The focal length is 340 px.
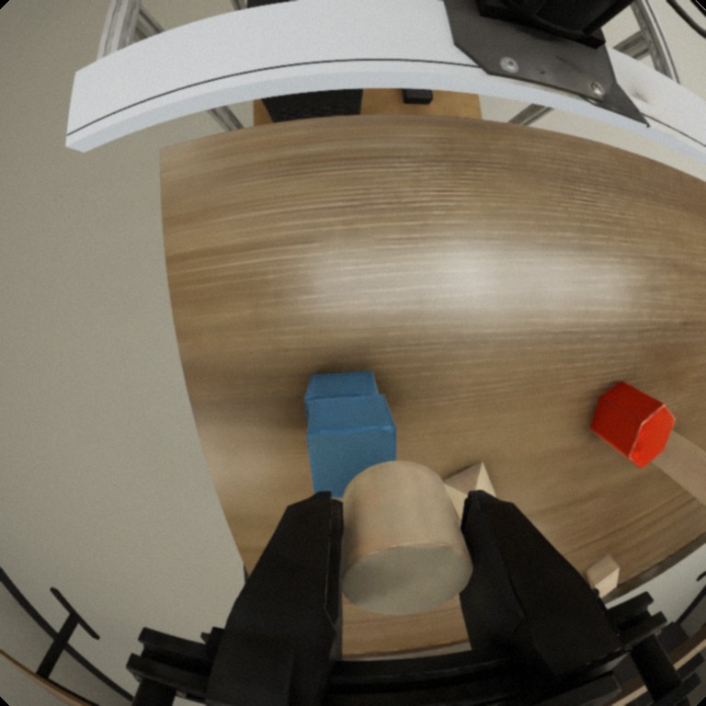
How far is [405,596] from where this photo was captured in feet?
0.203

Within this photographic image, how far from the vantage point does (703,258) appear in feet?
0.479

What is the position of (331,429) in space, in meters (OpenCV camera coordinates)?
(-0.007, 0.024, 0.106)

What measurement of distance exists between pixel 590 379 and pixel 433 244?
0.406 ft

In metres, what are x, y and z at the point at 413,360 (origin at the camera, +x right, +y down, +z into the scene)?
(0.029, 0.004, 0.160)

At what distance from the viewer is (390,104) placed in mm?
583

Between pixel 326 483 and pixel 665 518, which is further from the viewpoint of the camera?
pixel 665 518

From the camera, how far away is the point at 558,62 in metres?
0.121

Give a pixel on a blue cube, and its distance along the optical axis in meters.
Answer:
[358, 388], 0.139 meters

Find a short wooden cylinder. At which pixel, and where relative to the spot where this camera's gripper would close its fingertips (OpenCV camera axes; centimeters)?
[402, 567], offset (-0.2, 0.0, -2.0)

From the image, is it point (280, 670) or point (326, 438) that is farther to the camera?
point (326, 438)

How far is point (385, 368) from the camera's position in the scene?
6.32 inches

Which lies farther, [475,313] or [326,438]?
[475,313]

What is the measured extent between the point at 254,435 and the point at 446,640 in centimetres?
28.3

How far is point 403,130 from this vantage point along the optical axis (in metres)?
0.131

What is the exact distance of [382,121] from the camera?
12.9 cm

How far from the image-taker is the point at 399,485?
74mm

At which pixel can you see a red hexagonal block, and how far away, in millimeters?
(627, 427), 141 millimeters

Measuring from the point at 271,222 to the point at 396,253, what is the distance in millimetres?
58

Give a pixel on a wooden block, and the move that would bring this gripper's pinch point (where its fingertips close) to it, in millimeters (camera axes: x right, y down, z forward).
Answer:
[599, 571], offset (218, 159, 132)

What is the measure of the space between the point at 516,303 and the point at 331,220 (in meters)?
0.097
